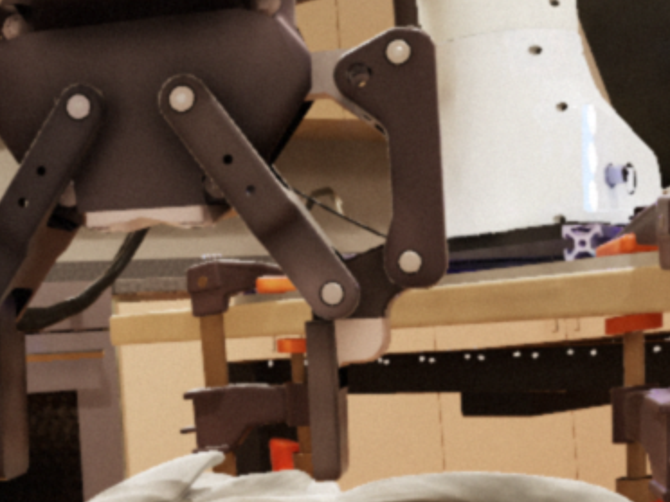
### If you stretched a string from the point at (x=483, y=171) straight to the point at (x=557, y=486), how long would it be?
The distance is about 21in.

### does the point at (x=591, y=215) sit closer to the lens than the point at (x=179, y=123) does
No

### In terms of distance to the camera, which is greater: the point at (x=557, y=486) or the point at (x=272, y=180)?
The point at (x=557, y=486) is further.

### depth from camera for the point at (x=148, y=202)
I'd say 12in.

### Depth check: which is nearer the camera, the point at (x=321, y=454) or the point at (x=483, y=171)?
The point at (x=321, y=454) is closer to the camera.

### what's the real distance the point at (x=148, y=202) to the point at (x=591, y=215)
roughly 25in

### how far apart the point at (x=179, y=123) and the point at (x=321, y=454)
I'd say 3in.

